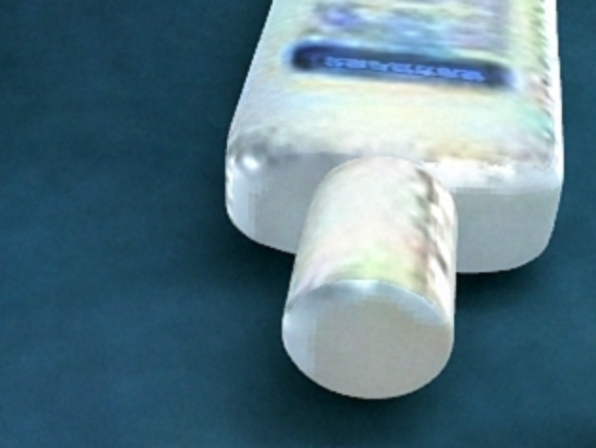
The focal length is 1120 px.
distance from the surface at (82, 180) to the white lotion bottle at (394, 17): 8.2 cm
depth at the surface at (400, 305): 19.4 cm
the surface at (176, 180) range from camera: 26.6 cm
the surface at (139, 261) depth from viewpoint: 24.3 cm
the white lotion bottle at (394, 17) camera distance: 26.0 cm
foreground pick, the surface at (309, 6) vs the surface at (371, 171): the surface at (371, 171)
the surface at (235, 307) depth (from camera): 23.2 cm
